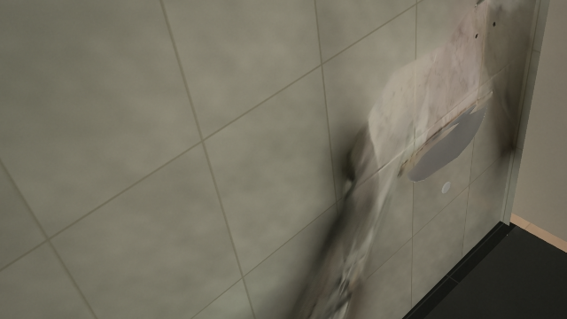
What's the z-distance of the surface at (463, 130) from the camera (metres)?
1.79 m

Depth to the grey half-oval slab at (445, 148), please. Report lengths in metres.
1.76 m

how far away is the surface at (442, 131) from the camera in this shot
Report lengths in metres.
1.70 m

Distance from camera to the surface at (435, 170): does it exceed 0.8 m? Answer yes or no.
yes

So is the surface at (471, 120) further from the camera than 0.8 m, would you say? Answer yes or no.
yes

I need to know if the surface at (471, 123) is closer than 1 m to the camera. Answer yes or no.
no

